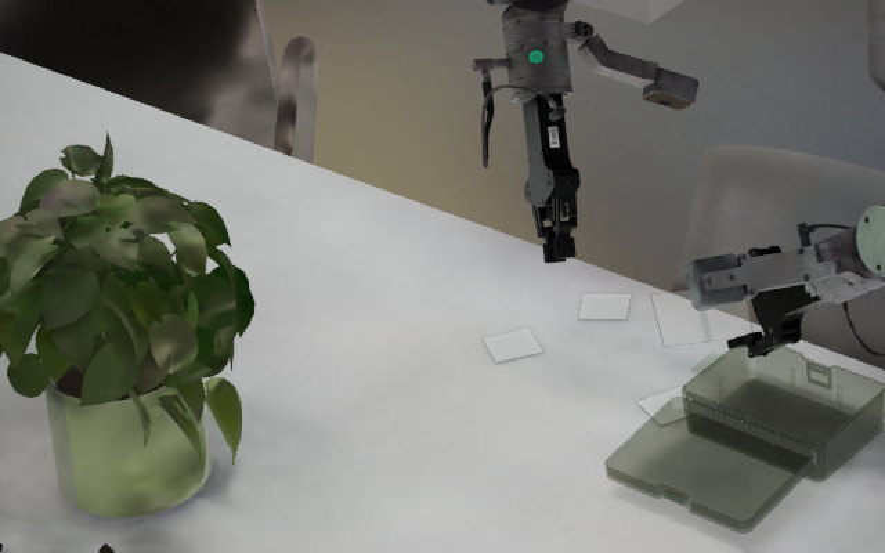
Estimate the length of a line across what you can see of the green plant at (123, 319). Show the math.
True size ≈ 31.8 cm
Edge pixels: (61, 170), (196, 491)
Size in the image = √((196 − 61)² + (491 − 170)²) = 348 px
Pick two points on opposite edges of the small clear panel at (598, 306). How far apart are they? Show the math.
True size ≈ 4.8 cm
Edge pixels: (580, 306), (629, 306)
Size in the image = 629 − 580 = 49 px
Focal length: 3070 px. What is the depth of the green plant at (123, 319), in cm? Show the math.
Distance from the camera = focal length × true size ÷ size in the image = 3070 × 31.8 ÷ 348 = 280.5 cm
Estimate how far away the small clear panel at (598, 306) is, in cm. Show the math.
Distance from the camera = focal length × true size ÷ size in the image = 3070 × 4.8 ÷ 49 = 300.7 cm
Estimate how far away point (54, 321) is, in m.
2.647
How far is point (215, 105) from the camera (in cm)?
398.6
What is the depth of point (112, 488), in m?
2.772
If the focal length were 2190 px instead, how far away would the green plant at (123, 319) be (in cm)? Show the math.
Distance from the camera = focal length × true size ÷ size in the image = 2190 × 31.8 ÷ 348 = 200.1 cm
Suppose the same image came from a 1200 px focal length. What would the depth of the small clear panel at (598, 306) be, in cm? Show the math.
Distance from the camera = focal length × true size ÷ size in the image = 1200 × 4.8 ÷ 49 = 117.6 cm
